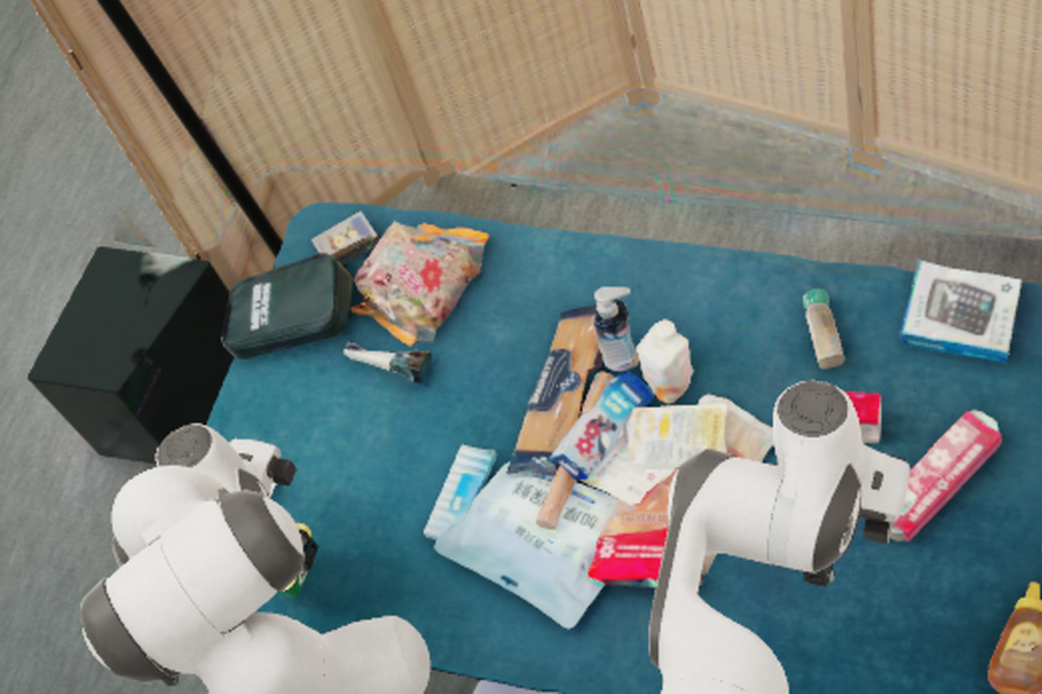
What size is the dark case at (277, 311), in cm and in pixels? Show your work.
Real size: about 19.6 cm
Edges: (223, 330), (350, 286)
Size in the image = sqrt((350 - 223)^2 + (330 - 286)^2) = 134 px
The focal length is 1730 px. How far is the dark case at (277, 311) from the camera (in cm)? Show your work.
Distance = focal length * real size / size in the image = 1730 * 19.6 / 134 = 253.0 cm
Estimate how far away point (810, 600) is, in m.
2.254
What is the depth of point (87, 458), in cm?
341.4
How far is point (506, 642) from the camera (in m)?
2.285
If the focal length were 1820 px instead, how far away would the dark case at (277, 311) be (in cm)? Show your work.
Distance = focal length * real size / size in the image = 1820 * 19.6 / 134 = 266.2 cm
